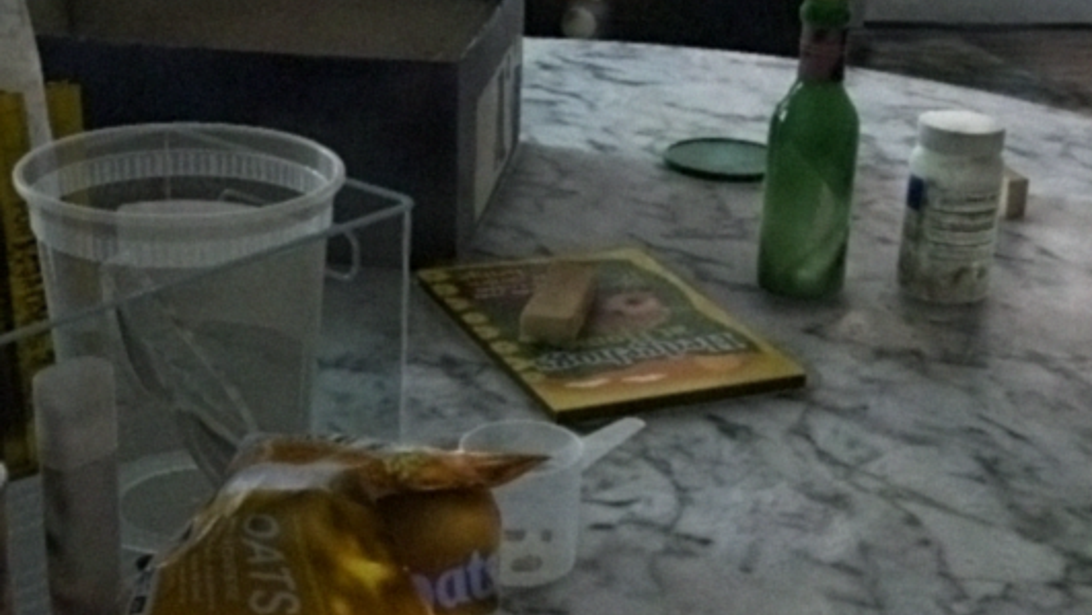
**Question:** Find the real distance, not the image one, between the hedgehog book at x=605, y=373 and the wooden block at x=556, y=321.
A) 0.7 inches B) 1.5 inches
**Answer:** B

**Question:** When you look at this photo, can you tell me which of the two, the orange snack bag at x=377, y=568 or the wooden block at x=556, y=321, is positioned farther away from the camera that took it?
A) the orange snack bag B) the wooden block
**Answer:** B

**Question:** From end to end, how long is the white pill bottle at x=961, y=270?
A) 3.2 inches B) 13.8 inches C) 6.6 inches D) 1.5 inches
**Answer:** A

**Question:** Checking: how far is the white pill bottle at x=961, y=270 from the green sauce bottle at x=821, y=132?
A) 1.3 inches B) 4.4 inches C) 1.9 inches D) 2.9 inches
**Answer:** B

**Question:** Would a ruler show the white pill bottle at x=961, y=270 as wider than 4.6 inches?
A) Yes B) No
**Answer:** B

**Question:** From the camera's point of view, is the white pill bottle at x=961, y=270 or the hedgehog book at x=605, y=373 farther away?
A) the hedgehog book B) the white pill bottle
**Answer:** B

